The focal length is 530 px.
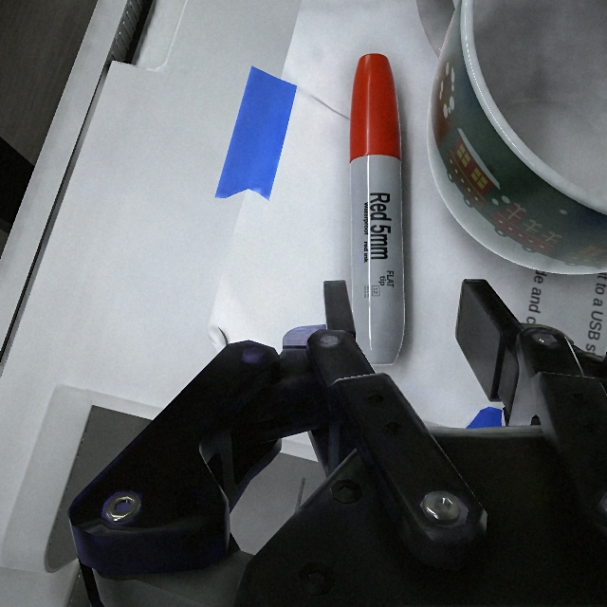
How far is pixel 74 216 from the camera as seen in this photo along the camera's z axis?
23.8cm

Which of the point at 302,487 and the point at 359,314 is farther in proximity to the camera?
the point at 302,487

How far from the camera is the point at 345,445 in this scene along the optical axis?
106mm

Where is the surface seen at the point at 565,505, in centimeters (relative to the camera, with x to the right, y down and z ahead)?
(4.0, 3.1, 8.1)

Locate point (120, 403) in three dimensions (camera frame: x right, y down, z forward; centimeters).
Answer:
(-7.7, 4.2, 22.5)

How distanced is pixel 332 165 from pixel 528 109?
0.091 m

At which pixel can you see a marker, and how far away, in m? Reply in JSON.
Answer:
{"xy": [370, 225], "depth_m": 0.219}

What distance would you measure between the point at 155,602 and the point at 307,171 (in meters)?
0.194

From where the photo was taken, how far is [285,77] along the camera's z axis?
25.1 centimetres

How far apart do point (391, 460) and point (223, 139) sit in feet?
0.645

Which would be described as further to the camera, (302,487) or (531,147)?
(302,487)

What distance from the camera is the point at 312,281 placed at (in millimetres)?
232

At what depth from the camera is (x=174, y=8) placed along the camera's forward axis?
27.8 cm

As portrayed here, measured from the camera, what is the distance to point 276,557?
76mm

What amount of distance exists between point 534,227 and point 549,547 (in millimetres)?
115

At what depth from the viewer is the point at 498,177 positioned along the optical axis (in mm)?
162

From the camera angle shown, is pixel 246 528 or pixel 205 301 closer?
pixel 205 301

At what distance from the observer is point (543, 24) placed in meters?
0.222
